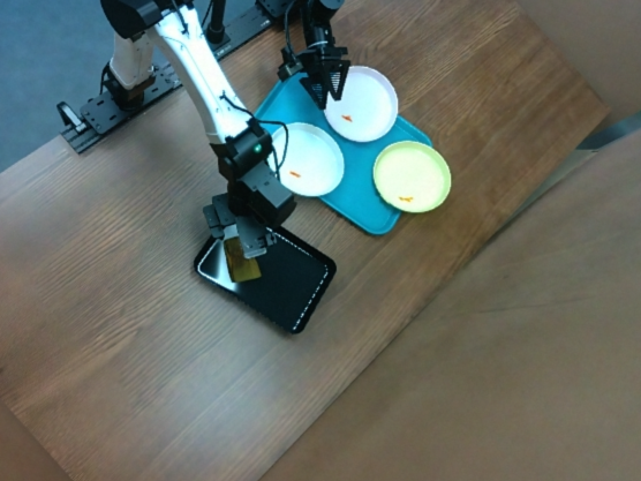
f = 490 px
Q: Quick check: the pale yellow plate at (407,166) wider than 400 mm? Return a boolean.
A: False
